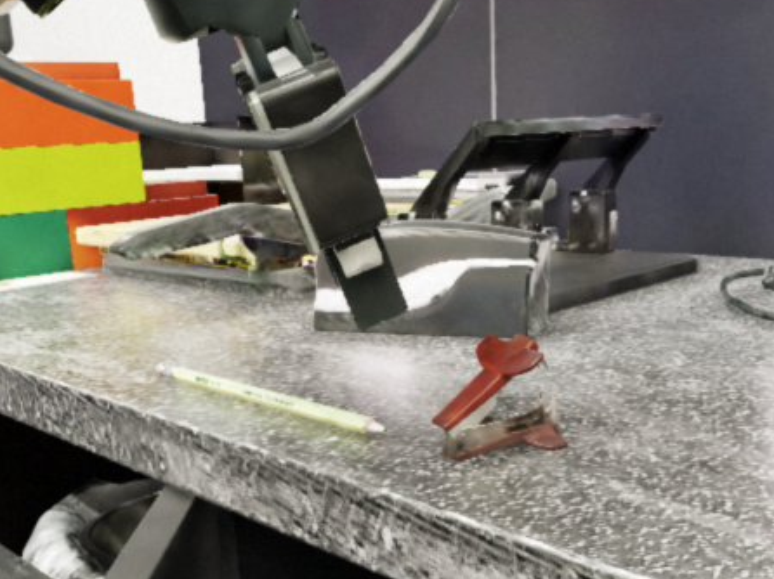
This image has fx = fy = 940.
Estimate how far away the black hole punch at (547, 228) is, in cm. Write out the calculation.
Actual size ≈ 13.8 cm
Endpoints: (517, 119), (569, 308)
Apparent size = √((569 - 517)² + (308 - 119)²) = 196 px
Distance from the camera = focal length · actual size / apparent size = 940 · 13.8 / 196 = 66.2 cm
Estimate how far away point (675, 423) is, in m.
0.412
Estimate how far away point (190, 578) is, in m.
0.442
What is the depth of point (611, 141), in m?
0.785
